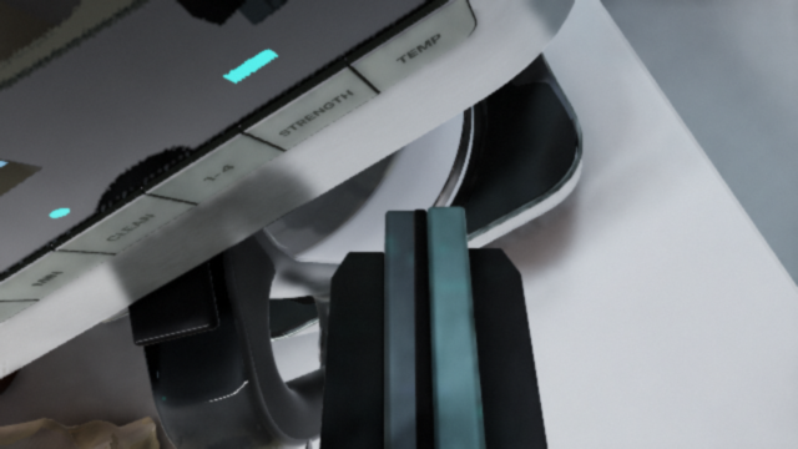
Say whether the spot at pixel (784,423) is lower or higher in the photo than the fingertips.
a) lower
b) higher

a

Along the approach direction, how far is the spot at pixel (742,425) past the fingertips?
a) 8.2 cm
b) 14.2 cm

a

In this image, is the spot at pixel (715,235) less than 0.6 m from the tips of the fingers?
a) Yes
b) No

a

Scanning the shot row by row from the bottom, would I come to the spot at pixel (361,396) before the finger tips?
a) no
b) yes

b

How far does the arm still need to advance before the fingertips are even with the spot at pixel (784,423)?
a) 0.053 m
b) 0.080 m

b

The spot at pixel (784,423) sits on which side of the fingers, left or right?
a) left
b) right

b

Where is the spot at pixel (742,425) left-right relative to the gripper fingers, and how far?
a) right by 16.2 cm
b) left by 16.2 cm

a

